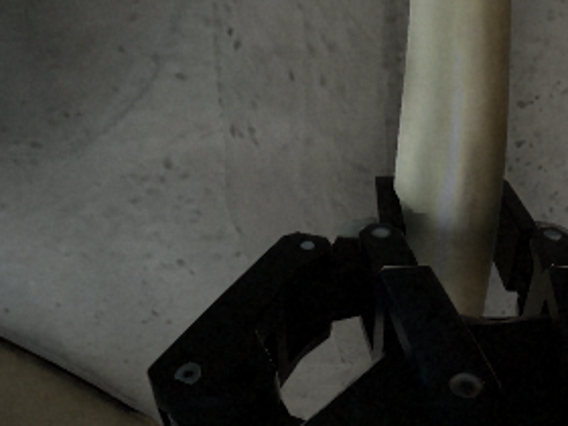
Input: camera to pixel (532, 404) distance pls
Measure in millimeters. Answer in a sentence.
Output: It's 73 mm away.
Input: What's the range from the camera to pixel (173, 147) in millimeters? Tell me briefly.
Output: 199 mm.
Input: What's the distance from my viewpoint to pixel (321, 378) in millimeters? Tell me briefly.
Output: 250 mm or so.
Input: depth from camera for pixel (246, 299)
Measure in millimeters. Answer in a sentence.
Output: It's about 103 mm away.
